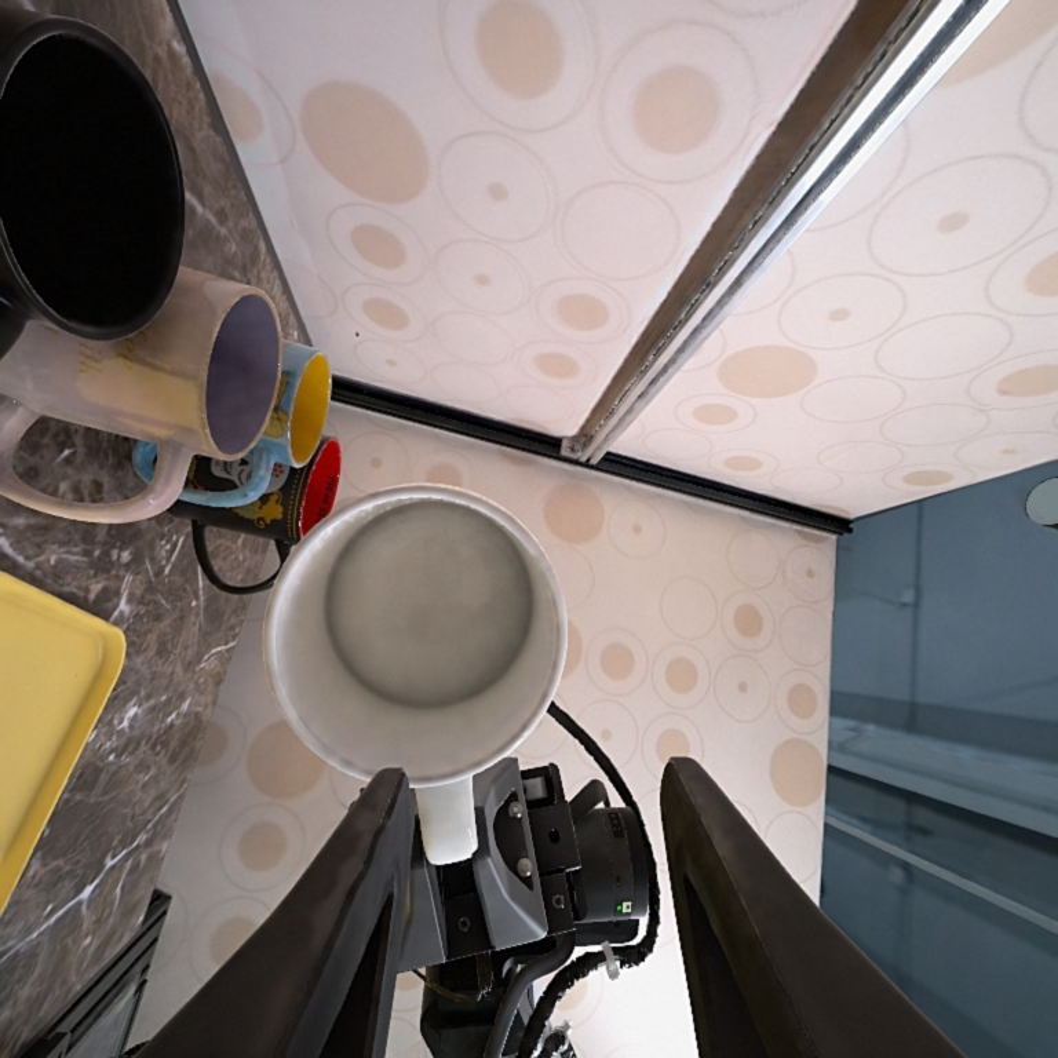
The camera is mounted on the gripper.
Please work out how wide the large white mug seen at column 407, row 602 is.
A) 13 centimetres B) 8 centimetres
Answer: B)
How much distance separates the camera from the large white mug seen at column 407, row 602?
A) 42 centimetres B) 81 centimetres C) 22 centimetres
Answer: C)
